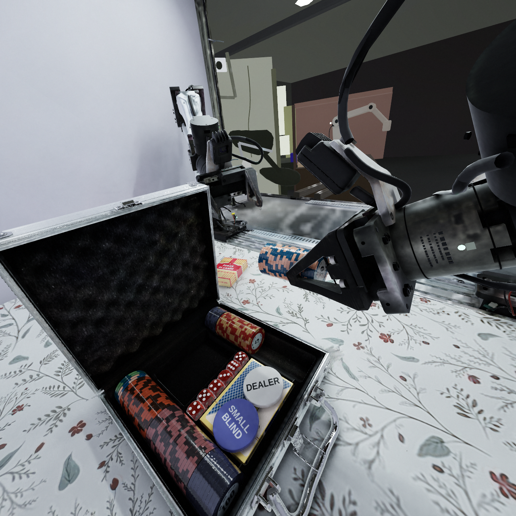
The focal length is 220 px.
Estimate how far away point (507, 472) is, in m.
0.20
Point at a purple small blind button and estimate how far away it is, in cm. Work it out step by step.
Location: (235, 414)
Opposite edges: (212, 425), (259, 425)
Apparent size = 259 - 212 = 47 px
True size: about 4.8 cm
Distance = focal length * true size / apparent size = 220 * 4.8 / 47 = 22.5 cm
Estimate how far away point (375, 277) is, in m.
0.17
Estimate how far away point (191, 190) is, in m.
0.27
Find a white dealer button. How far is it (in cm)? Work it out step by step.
Location: (260, 380)
Opposite edges: (263, 366), (263, 407)
Apparent size = 407 - 366 = 41 px
True size: about 4.7 cm
Distance = focal length * true size / apparent size = 220 * 4.7 / 41 = 25.2 cm
